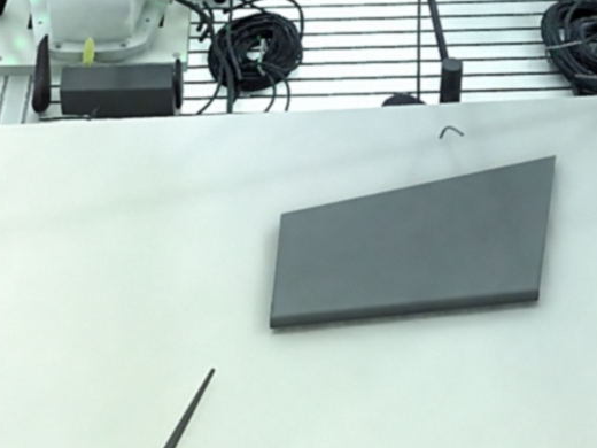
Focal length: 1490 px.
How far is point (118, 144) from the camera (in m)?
1.542
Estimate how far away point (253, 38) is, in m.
1.860
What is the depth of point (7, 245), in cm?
142.8
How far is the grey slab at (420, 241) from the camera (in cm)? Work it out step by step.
True size ~ 25.9 cm
Opposite edges: (276, 256), (547, 228)
Size in the image = sqrt((547 - 276)**2 + (256 - 228)**2) = 272 px
Distance from the camera = focal length * true size / size in the image = 1490 * 25.9 / 272 = 141.9 cm
